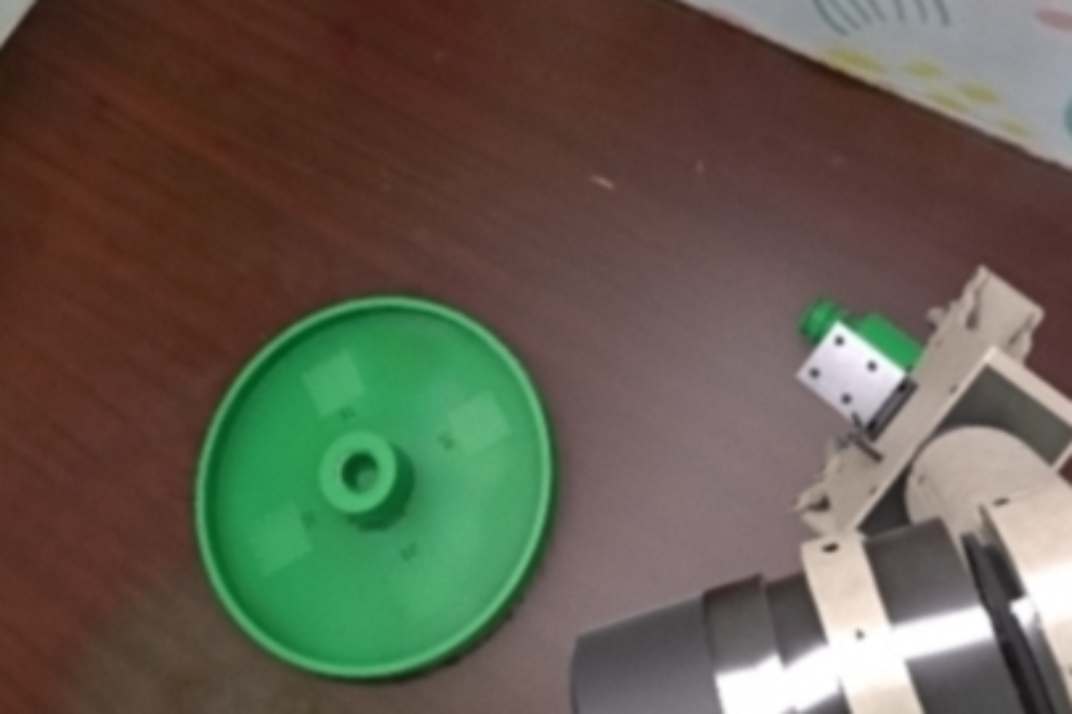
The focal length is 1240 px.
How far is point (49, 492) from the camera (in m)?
0.738
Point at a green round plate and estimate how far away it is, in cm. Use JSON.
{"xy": [431, 471], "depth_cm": 68.5}
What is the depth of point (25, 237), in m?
0.809
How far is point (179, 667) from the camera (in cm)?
68.2
